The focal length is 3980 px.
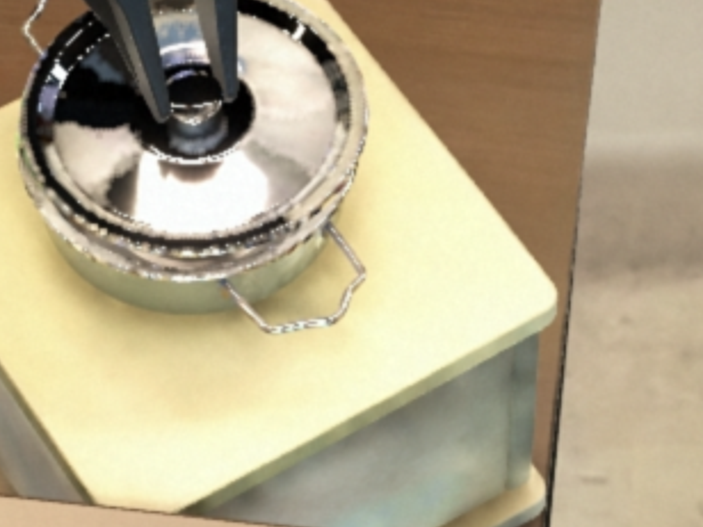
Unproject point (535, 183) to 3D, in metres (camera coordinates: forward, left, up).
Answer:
(1.303, -0.060, 0.026)

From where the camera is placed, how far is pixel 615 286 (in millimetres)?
2132

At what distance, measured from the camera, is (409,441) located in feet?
3.83

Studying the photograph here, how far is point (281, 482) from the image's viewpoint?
44.98 inches

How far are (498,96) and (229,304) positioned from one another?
0.703 ft

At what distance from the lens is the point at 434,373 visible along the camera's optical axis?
1.13m

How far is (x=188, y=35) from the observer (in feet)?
3.73

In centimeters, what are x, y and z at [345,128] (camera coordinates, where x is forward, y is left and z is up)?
(111.4, 0.2, 3.8)

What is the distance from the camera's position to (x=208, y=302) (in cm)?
113.4

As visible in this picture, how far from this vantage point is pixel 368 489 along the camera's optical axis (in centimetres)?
117.6

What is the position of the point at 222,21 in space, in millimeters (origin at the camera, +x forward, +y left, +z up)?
(1091, 35, 66)

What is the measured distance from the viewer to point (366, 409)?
3.693 feet

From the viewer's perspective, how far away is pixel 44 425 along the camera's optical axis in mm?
1123

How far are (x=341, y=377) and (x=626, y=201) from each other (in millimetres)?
1044
